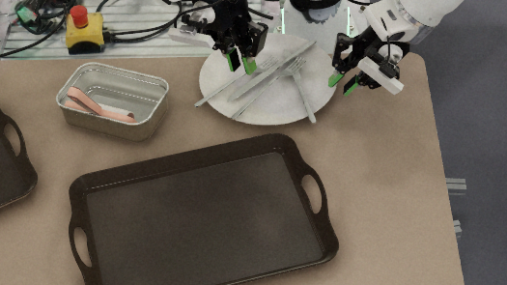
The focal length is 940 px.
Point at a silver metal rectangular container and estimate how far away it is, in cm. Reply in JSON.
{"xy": [117, 85], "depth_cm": 176.9}
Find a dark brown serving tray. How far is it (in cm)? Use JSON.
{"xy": [132, 241], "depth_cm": 151.6}
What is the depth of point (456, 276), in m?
1.450
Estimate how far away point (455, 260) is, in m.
1.472
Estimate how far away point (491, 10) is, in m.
3.376
